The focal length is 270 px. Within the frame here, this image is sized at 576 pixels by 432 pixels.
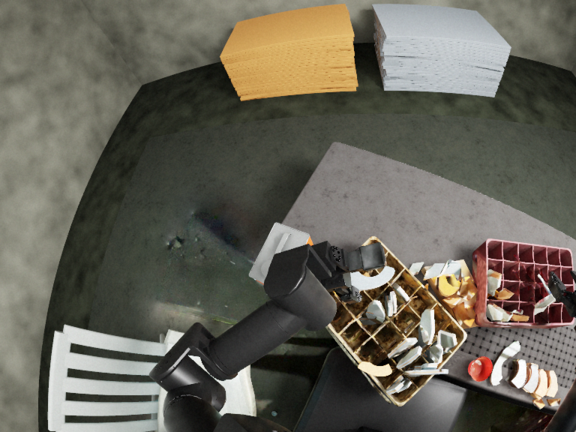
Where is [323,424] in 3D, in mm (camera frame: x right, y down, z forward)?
(127, 742, 756)

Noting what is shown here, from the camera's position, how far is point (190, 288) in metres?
1.397

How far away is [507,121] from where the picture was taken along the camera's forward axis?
1379mm

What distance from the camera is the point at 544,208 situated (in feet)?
3.550

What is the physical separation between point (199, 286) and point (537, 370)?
5.200 feet

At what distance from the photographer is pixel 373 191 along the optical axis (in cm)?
101.3

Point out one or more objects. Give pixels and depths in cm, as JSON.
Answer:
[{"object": "grey angular slab", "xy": [453, 269], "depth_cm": 75.5}]

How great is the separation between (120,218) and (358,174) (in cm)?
171.7

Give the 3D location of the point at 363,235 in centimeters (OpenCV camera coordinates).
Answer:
(27.2, 6.9, 94.8)

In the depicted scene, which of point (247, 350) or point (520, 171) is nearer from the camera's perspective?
point (247, 350)

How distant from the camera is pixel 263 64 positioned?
1.653m

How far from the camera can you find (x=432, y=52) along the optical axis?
1338 millimetres

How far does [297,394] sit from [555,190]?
1.896 m

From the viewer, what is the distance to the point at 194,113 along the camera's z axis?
2087 millimetres

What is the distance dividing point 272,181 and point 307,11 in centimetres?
138.6

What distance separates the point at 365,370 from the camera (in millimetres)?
643

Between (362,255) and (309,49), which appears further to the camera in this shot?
(309,49)

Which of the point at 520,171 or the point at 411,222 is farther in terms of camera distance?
the point at 520,171
